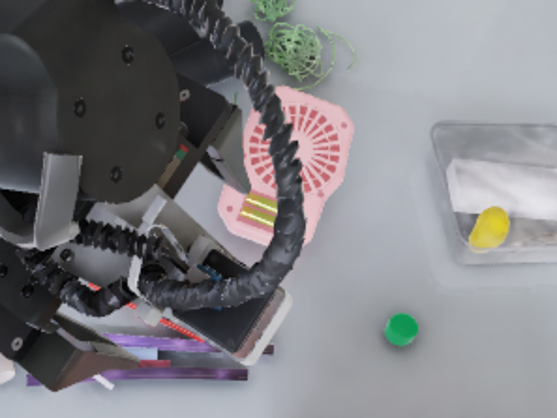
[request] depth from camera for the spot at pixel (122, 403)
(in millimeters) Digits only.
[reply] 734
[request] Which one is farther, camera-wise: the dark stick at (180, 373) or the spot at pixel (312, 30)?
[reply] spot at pixel (312, 30)
[request] How far away does the clear plastic container at (467, 255) sit from the point where this was shot? (in millimeters) Digits only.
[reply] 835
[request] Which is at less depth: the spot at pixel (541, 12) or the spot at pixel (216, 14)?
[reply] spot at pixel (216, 14)
[request] The green string at (295, 64) is how far from the camera? (in millimeters) Digits only.
[reply] 906
[request] What depth does the camera see the spot at pixel (104, 349) at? (in millimeters) Digits only.
[reply] 489
